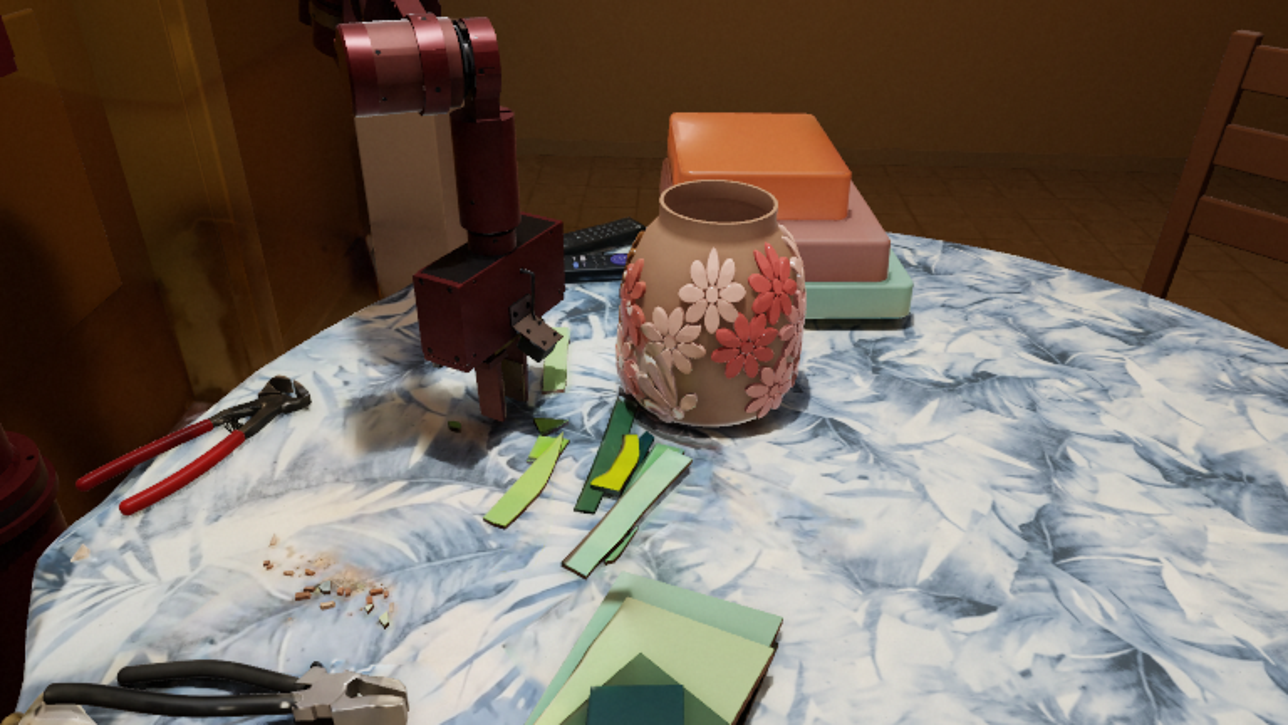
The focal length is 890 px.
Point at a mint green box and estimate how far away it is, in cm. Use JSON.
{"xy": [856, 301], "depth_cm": 91.0}
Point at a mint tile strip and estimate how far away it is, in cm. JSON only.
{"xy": [639, 495], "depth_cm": 68.6}
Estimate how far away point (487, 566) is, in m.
0.631
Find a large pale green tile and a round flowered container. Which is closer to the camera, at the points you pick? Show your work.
Large pale green tile: pixel (649, 630), depth ≈ 55.7 cm
Round flowered container: pixel (700, 255), depth ≈ 70.2 cm
Comparison: 55.7 < 70.2
Closer: large pale green tile
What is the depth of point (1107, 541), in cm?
66.6
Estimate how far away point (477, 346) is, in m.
0.677
